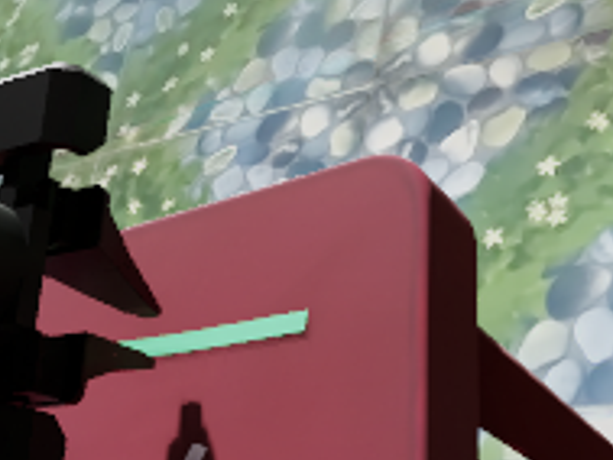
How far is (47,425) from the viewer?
0.465 meters

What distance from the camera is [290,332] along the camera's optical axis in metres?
0.548

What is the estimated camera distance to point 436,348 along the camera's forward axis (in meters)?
0.514

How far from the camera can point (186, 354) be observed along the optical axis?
57.9 centimetres

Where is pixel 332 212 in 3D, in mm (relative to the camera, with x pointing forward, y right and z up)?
(573, 12, 8)

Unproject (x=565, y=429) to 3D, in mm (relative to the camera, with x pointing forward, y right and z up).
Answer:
(641, 136, -104)

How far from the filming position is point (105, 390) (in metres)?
0.597

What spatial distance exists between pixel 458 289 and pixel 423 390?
0.067 metres

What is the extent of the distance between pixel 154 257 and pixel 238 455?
13.5 cm

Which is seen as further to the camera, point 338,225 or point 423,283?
point 338,225

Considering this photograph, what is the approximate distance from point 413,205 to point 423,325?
2.41 inches

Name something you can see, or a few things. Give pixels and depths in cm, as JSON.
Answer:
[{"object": "green strip", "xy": [222, 335], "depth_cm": 57.1}]

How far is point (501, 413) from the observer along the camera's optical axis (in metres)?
0.578

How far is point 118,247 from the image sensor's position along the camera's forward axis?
0.523m

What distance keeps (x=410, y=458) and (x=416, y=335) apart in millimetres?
55

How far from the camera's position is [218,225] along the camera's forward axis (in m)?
0.612
